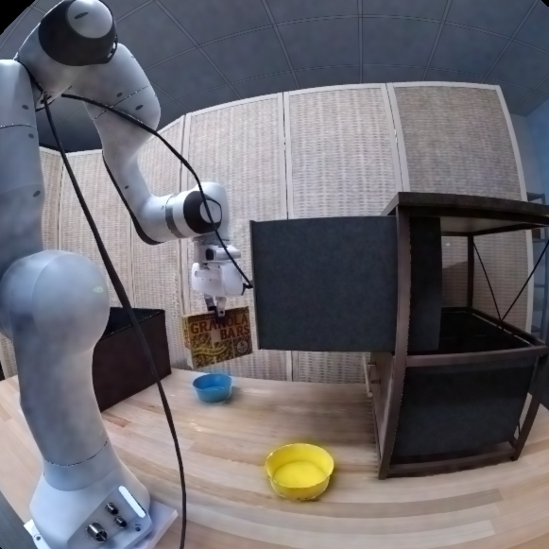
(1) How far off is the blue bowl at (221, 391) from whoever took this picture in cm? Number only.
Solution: 67.1
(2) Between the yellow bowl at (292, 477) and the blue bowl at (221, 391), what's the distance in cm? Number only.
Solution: 34.8
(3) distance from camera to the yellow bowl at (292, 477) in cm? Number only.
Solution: 37.3
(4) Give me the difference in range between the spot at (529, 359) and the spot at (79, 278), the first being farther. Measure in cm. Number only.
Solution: 9.0
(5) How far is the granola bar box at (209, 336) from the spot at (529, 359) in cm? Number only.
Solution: 64.8
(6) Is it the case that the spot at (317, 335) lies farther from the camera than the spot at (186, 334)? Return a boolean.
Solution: False
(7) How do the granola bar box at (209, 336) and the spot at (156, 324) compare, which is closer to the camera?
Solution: granola bar box at (209, 336)
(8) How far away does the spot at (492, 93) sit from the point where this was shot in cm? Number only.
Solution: 54.8
